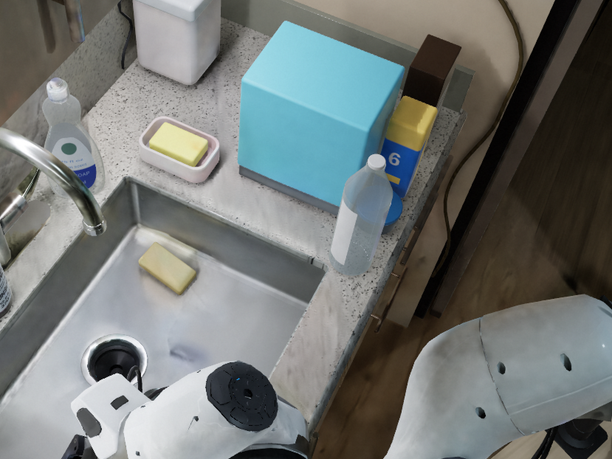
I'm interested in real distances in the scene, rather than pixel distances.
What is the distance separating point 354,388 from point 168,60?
1.06m

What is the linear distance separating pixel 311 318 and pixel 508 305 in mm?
1220

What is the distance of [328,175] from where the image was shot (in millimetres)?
1308

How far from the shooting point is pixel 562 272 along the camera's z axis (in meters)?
2.42

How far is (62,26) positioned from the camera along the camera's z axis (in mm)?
694

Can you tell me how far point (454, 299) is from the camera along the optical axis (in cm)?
232.8

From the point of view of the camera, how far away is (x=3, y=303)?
1.19m

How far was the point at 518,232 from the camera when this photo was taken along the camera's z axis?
249.7cm

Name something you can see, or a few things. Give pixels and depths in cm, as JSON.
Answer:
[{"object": "pale pink soap dish", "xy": [161, 163], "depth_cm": 138.8}, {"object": "light blue box", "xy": [305, 90], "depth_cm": 122.8}, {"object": "yellow sponge", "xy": [154, 257], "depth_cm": 145.8}, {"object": "tall clear bottle", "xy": [353, 254], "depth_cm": 126.1}]

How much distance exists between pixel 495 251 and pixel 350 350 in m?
1.31

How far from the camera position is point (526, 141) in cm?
160.7

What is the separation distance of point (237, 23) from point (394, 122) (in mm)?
524

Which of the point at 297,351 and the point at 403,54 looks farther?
the point at 403,54

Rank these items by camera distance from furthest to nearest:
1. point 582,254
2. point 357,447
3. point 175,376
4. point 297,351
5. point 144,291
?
point 582,254
point 357,447
point 144,291
point 175,376
point 297,351

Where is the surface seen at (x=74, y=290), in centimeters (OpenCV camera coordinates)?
(-40.8, 10.7, 139.0)

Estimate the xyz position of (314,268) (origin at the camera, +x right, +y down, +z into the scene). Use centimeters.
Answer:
(1.4, 6.8, 135.9)

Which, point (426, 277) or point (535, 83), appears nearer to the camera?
point (535, 83)

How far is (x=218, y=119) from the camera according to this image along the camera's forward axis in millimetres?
1491
